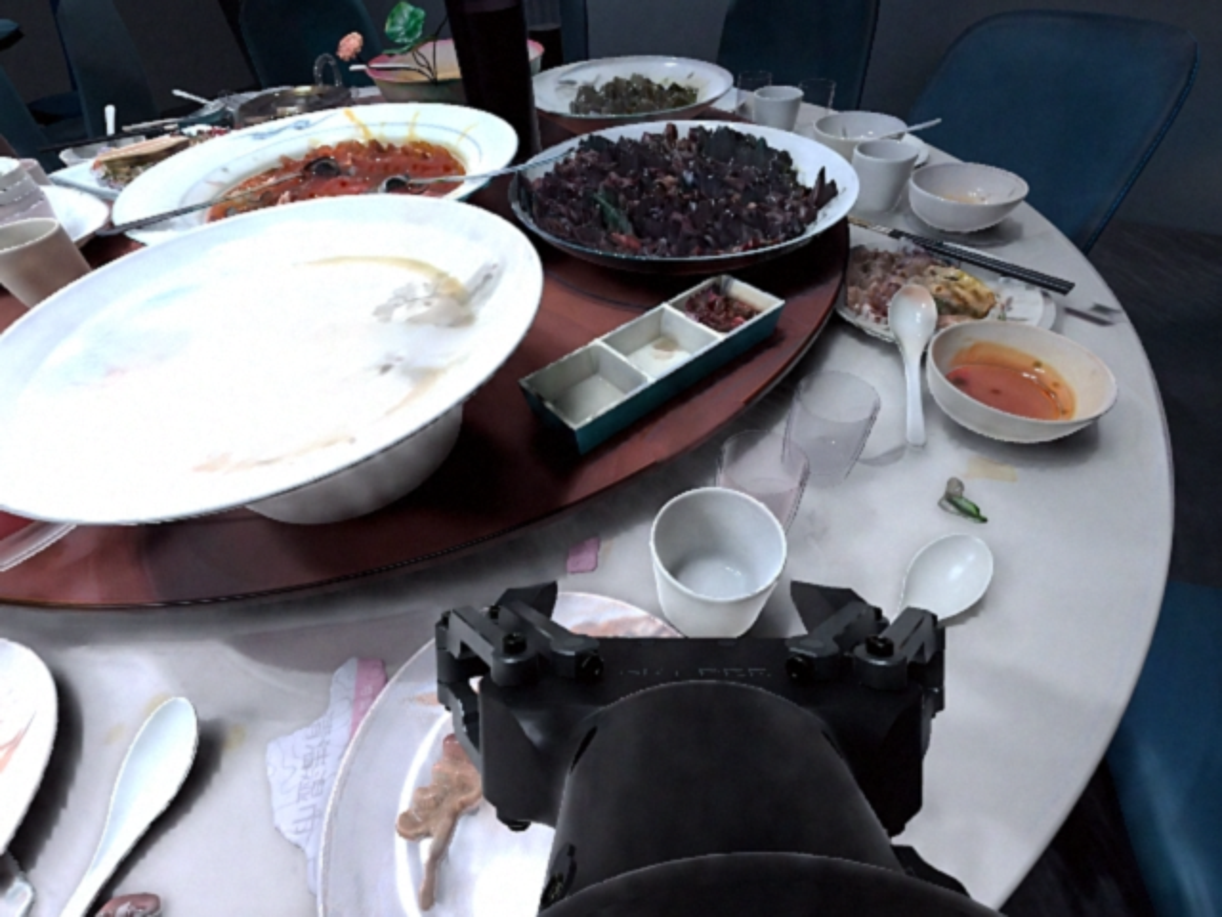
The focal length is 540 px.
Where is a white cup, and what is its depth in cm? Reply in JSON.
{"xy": [718, 585], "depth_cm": 34.0}
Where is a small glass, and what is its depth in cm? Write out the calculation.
Position in the image: (814, 417)
Edge pixels: (788, 412), (864, 445)
Size in pixels = √((864 − 788)² + (445 − 412)²) = 83 px
Actual size ≈ 5.5 cm
Distance = focal length × actual size ÷ size in pixels = 540 × 5.5 ÷ 83 = 35.8 cm
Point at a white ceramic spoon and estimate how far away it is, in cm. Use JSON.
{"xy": [936, 579], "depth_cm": 33.6}
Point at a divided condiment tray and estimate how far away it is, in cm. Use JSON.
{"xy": [665, 341], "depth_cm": 43.9}
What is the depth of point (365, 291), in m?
0.366
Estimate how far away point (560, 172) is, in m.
0.596
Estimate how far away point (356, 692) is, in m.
0.311
